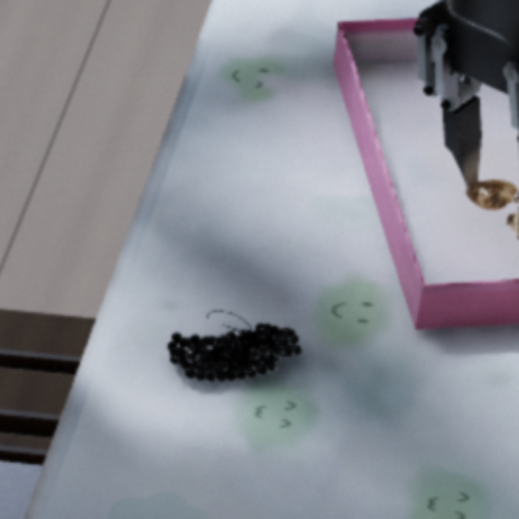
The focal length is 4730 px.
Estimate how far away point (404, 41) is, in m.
2.910
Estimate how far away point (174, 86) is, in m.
3.949
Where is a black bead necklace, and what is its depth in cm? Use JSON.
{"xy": [215, 361], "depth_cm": 259.3}
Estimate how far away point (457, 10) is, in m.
2.575
